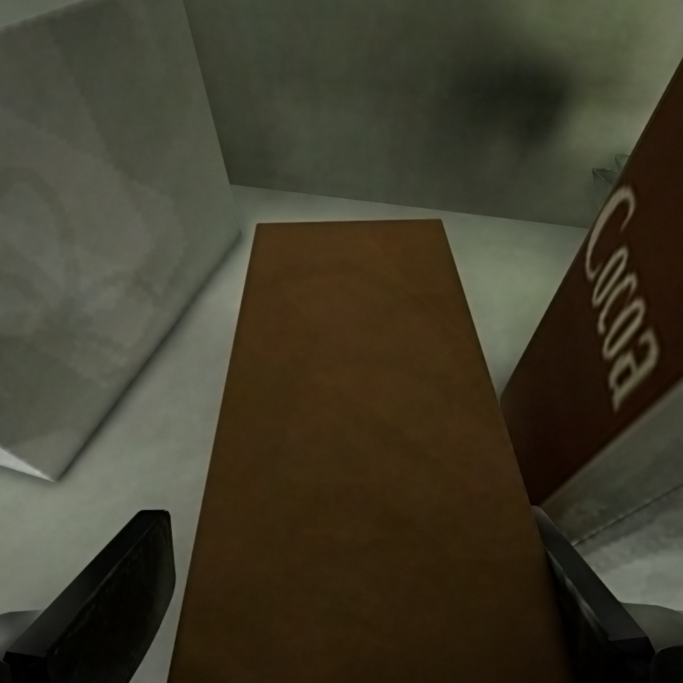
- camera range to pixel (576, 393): 0.10m
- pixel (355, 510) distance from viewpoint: 0.08m
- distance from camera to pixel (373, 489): 0.08m
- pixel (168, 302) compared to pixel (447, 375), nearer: Pixel (447, 375)
